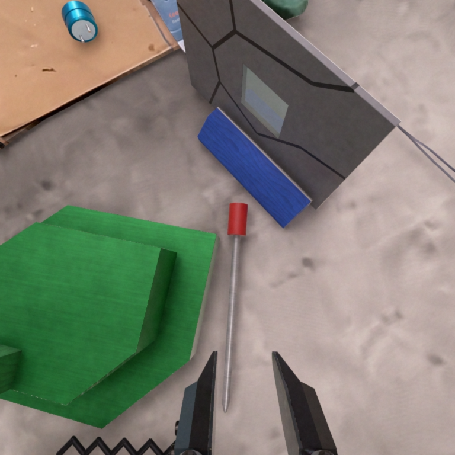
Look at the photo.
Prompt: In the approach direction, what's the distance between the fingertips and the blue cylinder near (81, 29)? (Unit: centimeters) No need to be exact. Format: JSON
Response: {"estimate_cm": 17}

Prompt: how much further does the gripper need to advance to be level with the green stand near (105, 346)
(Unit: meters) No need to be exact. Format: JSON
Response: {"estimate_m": 0.02}

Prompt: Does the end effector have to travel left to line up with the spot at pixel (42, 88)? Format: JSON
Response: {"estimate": true}

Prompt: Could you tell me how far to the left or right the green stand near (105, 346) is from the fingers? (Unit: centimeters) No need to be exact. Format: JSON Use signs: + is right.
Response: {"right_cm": -8}

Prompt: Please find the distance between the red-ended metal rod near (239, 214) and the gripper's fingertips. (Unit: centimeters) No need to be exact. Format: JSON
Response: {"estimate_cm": 11}

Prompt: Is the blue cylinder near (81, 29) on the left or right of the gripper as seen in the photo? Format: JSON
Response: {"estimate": "left"}

